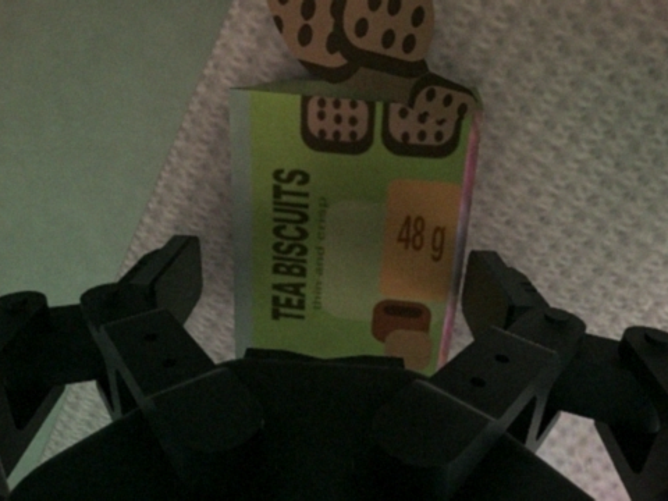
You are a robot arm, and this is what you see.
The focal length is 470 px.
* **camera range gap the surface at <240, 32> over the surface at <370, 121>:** 3.1 cm
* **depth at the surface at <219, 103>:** 18.0 cm
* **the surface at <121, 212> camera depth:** 97.7 cm
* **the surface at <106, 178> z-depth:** 94.9 cm
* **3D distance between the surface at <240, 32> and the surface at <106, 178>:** 89.5 cm
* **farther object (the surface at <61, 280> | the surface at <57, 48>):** The surface at <61, 280>
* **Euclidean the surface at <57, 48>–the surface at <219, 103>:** 88.1 cm
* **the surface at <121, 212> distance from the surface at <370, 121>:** 95.8 cm
